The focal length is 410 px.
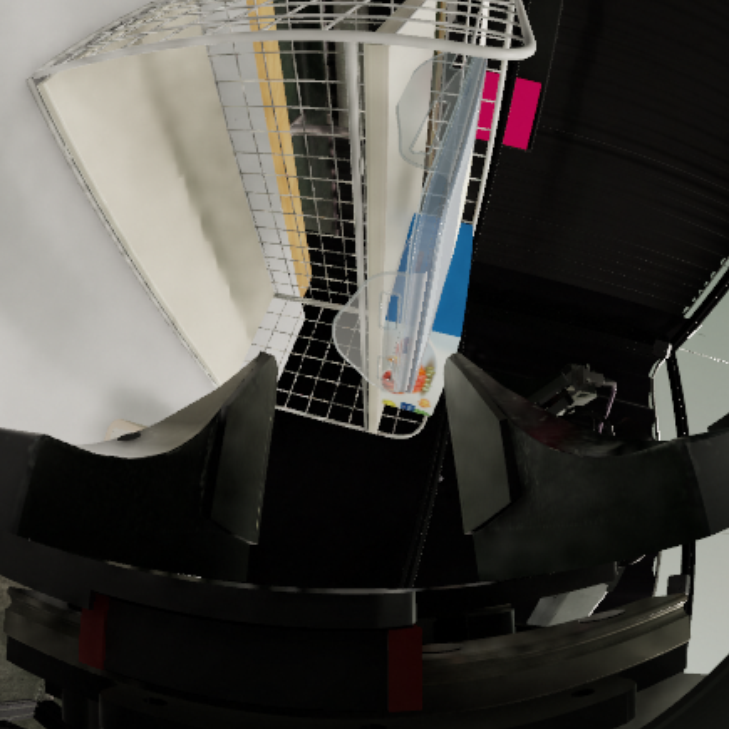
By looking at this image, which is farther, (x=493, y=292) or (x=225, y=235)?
(x=493, y=292)

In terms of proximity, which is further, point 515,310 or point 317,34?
point 515,310

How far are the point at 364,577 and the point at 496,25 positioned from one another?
210.9 centimetres

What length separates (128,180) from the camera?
8.67 inches

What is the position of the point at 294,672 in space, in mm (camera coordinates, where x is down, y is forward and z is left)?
(26, 27, 5)

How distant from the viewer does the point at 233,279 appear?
411 mm

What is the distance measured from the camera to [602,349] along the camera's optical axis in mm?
1745

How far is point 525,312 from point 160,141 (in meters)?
1.52

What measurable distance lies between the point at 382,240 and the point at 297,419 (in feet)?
4.69

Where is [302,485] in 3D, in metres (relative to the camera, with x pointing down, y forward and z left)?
(0.437, 1.417, 0.220)

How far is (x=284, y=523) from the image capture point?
4.429 ft

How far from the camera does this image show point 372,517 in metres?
1.39

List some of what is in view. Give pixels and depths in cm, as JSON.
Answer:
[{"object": "shelf board", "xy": [205, 262], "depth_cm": 34.7}]

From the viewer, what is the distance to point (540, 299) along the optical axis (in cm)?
160.2

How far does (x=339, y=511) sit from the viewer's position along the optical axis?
138.6cm

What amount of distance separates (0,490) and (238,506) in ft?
0.25

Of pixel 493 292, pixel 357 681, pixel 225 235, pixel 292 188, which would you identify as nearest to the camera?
pixel 357 681

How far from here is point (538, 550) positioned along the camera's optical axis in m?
0.07
